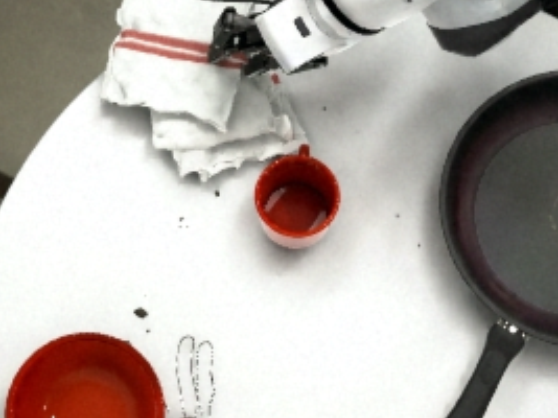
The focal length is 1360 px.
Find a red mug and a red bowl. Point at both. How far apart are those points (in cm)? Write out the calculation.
Red mug: at (301, 182), depth ~ 153.4 cm
Red bowl: at (65, 393), depth ~ 146.8 cm
Gap across the image ~ 34.4 cm
Depth gap = 153.4 - 146.8 = 6.6 cm
Distance = sqrt(gap across the image**2 + depth gap**2) = sqrt(34.4**2 + 6.6**2) = 35.0 cm
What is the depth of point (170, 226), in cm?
152.5
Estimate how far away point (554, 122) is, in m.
1.542
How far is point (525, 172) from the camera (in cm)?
152.7
